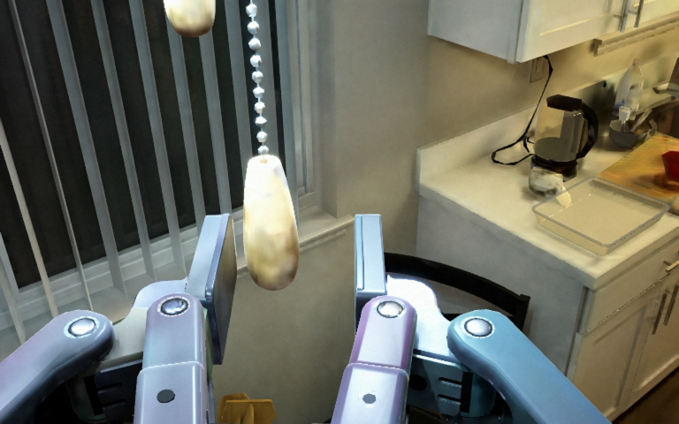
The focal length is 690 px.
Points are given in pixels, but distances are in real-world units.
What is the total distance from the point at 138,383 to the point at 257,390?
2.037m

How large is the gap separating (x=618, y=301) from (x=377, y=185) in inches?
29.35

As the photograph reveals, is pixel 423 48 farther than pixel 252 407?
Yes

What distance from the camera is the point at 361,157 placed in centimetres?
195.3

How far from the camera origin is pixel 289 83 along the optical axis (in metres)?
1.716

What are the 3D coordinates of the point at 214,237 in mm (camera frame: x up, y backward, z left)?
(-6, -177, 32)

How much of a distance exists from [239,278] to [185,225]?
20.2 cm

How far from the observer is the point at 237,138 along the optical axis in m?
1.829

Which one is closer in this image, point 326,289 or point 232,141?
point 232,141

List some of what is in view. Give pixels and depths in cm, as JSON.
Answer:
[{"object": "chair", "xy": [510, 306], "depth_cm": 173.0}]

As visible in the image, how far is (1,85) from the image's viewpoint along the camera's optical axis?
141.1 centimetres

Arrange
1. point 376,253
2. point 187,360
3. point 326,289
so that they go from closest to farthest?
point 187,360
point 376,253
point 326,289

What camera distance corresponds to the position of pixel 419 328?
0.151 metres

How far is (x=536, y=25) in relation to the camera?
1674mm

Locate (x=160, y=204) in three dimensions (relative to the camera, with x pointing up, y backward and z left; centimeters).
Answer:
(1.9, -176.6, 45.7)

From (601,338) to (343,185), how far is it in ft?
2.803

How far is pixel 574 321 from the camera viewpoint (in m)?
1.841

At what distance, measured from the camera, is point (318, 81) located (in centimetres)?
183.7
